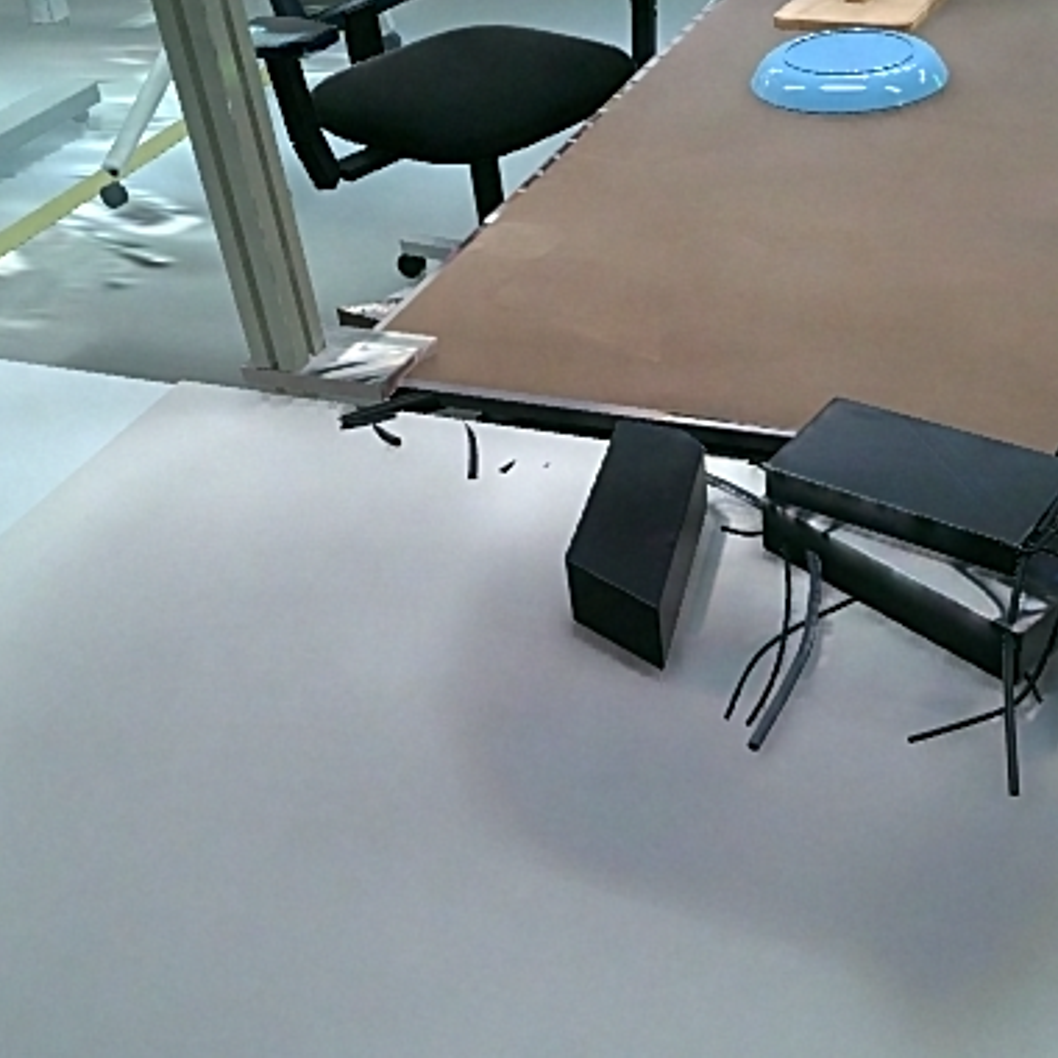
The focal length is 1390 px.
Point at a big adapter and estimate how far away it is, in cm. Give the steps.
Position in the image: (652, 552)
Edges: (576, 524), (695, 556)
Size in pixels = √((695 - 576)² + (556 - 524)²) = 123 px
Physical size ≈ 7.2 cm
Depth = focal length · physical size / size in pixels = 1390 · 7.2 / 123 = 81.4 cm
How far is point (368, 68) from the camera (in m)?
2.502
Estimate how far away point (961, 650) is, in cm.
72.1
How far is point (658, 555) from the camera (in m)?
0.749
